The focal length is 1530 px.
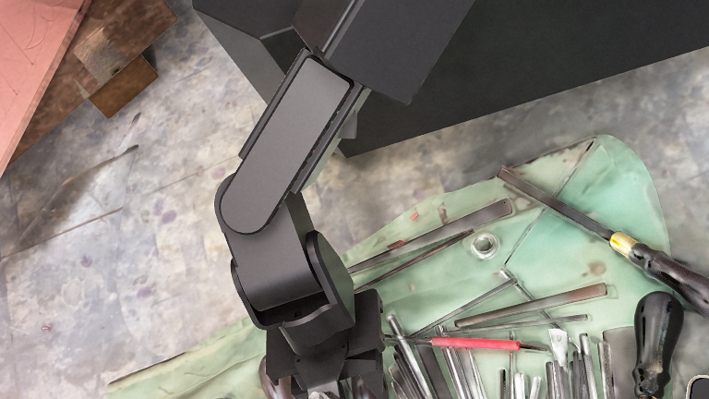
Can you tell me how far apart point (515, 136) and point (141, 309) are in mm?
414

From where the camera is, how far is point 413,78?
1.145 meters

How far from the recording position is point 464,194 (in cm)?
146.4

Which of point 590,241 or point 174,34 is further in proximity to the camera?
point 174,34

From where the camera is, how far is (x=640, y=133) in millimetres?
1428

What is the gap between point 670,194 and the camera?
1.386 meters

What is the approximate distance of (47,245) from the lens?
1.626 meters

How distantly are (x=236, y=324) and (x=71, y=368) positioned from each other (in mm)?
185

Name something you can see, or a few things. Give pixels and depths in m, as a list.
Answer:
- flat steel bar (486, 214): 1.439 m
- thin dark rod (417, 259): 1.438 m
- black handled chisel (657, 307): 1.293 m
- flat chisel (651, 260): 1.330 m
- small chisel (487, 295): 1.395 m

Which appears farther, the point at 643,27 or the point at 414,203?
the point at 414,203

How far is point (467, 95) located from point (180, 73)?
1.290 ft

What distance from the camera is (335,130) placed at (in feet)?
3.841

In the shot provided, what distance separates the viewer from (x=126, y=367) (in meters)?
1.513

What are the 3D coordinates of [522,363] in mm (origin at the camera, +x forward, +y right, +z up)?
(1352, 149, -145)

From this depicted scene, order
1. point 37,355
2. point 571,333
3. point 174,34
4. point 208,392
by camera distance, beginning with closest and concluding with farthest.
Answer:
point 571,333, point 208,392, point 37,355, point 174,34

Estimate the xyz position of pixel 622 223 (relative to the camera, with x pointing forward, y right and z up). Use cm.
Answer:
(138.8, 24.4, -2.1)

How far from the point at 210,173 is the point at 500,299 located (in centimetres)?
36.7

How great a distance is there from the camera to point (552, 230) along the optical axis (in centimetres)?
140.7
